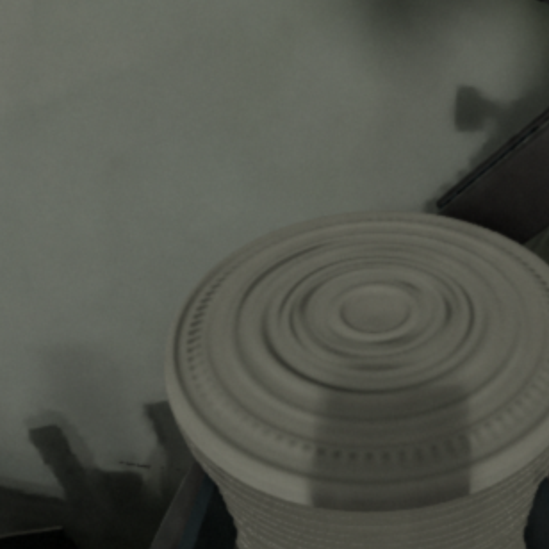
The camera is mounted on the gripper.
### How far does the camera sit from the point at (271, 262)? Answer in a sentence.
From the viewpoint of this photo, the point at (271, 262) is 14.2 centimeters away.

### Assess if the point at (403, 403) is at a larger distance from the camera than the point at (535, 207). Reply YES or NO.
NO

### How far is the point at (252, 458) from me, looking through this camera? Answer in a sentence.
The distance between the lens and the point at (252, 458) is 9.3 centimeters.

